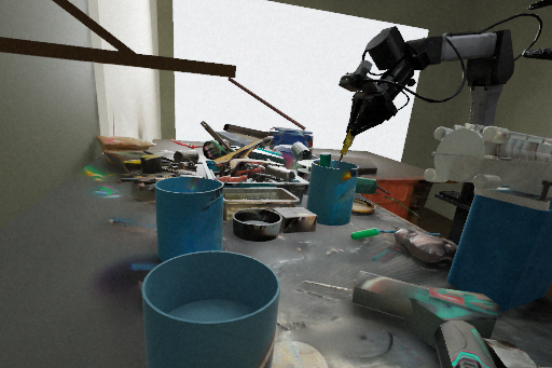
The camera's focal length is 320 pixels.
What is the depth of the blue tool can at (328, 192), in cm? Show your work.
Real size ≈ 10.3 cm
Edge pixels: (308, 189), (353, 196)
Size in pixels = sqrt((353 - 308)^2 + (196 - 189)^2) = 46 px
Depth = focal length * real size / size in pixels = 320 * 10.3 / 46 = 71.7 cm
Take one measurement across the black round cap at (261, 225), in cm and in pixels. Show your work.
Real size ≈ 9.4 cm
Edge pixels: (232, 225), (281, 225)
Size in pixels = 281 - 232 = 49 px
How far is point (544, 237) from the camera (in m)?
0.438
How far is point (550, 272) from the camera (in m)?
0.494
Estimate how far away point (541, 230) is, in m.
0.423
